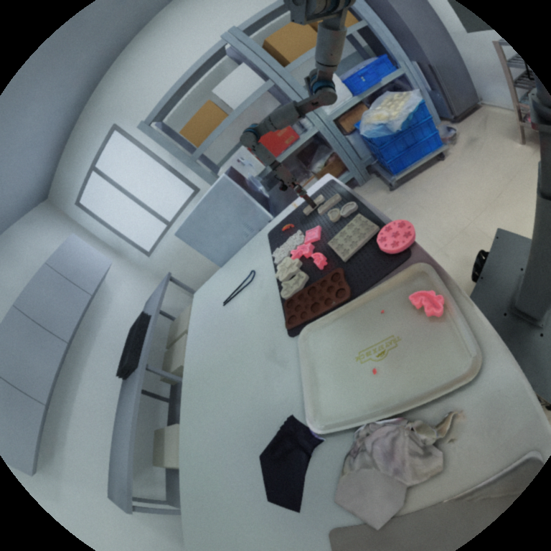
between the white tray seen at (351, 331) and the brown round button mould seen at (323, 295) which is further from camera
brown round button mould
What's the distance from my viewpoint to the black bag seen at (299, 445), in mm? Leave out the unit.
397
What distance is there between the spot at pixel (458, 347) and the brown round button mould seen at (323, 295), in mm? Leave out the unit.
366
If I'm looking through this camera, how far away is the spot at pixel (210, 447), in mm? Leave out the unit.
566
Give the depth of the grey flower sheet mould seen at (356, 233) relative to the camera. Measure in mm. Leave out the unit.
622
farther from camera: the crumpled cloth seen at (410, 463) or the spot at pixel (423, 409)?
spot at pixel (423, 409)
